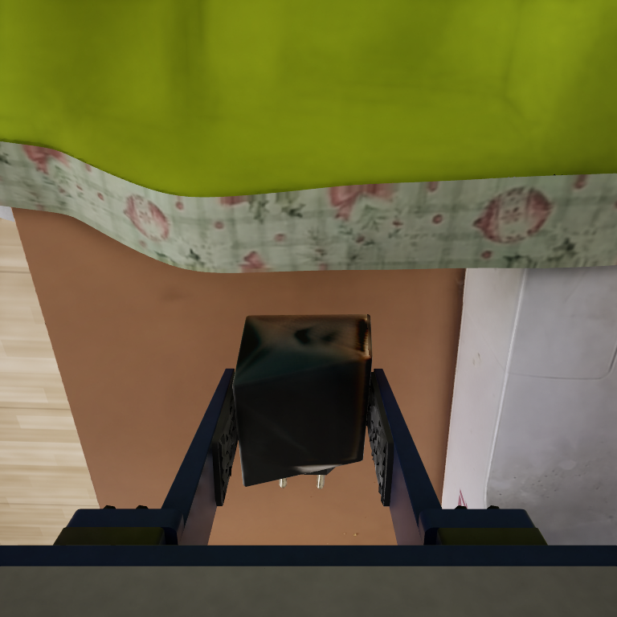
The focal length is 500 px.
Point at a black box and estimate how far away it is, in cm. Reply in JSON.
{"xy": [298, 381], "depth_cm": 18.0}
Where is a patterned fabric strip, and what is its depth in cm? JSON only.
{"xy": [234, 227], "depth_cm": 21.0}
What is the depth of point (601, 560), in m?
0.102
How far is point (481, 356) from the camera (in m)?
0.278
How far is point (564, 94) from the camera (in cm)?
17.1
